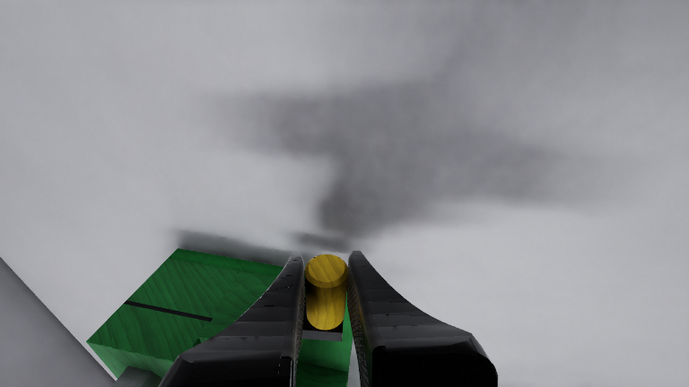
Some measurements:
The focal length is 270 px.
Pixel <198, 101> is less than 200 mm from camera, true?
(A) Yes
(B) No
A

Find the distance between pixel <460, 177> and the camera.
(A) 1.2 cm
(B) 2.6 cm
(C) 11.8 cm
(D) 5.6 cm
C

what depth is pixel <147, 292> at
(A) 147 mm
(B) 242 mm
A

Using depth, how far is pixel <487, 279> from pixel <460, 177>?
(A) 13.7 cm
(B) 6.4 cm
B

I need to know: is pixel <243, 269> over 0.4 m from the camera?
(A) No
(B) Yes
A

